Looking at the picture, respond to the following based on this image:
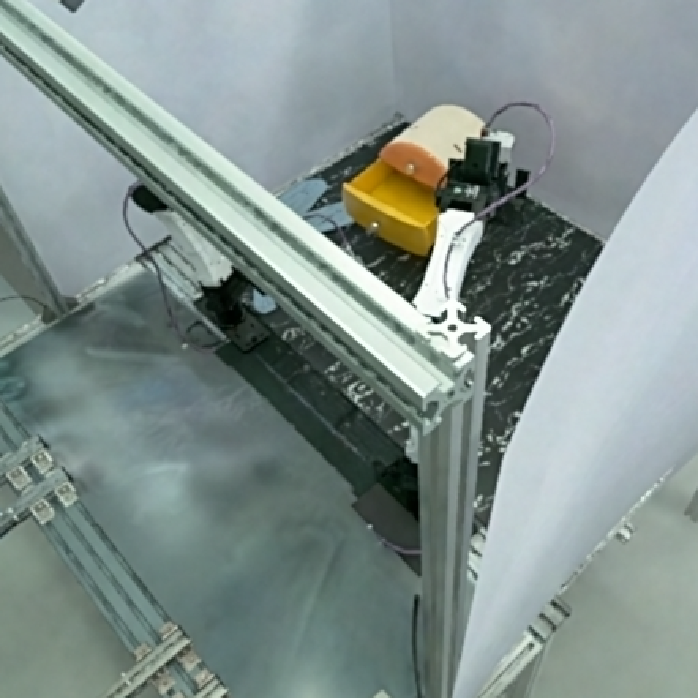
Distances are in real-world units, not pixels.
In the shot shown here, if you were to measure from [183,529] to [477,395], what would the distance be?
3.598 feet

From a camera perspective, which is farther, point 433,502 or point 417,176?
point 417,176

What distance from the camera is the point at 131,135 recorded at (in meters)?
0.57

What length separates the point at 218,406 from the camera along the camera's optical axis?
1620 millimetres

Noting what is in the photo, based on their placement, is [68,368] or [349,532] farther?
[68,368]

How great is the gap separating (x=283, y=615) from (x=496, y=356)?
659 mm

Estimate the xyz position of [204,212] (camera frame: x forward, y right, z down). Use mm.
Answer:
(520, -94, -89)

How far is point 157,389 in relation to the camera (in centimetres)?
165.9

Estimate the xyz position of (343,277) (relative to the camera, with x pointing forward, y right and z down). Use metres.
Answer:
(0.471, -0.003, -0.043)

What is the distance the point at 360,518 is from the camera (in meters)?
1.45

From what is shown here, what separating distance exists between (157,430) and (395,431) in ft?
1.55

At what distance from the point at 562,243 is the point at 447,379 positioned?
146.7 cm

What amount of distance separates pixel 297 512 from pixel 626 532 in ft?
1.97

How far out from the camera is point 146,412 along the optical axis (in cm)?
162.6

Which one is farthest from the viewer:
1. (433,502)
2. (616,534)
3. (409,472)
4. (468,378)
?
(616,534)

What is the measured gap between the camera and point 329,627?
1333mm

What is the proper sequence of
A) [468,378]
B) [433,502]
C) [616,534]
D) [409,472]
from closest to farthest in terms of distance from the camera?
1. [468,378]
2. [433,502]
3. [409,472]
4. [616,534]

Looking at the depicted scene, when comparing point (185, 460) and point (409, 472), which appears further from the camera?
point (185, 460)

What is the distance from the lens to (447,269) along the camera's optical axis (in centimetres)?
113.1

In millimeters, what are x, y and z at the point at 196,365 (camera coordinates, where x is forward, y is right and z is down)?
(1688, -318, 33)

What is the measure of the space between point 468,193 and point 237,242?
740 mm

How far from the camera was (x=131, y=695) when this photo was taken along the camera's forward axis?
1.29 meters

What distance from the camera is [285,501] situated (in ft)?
4.85
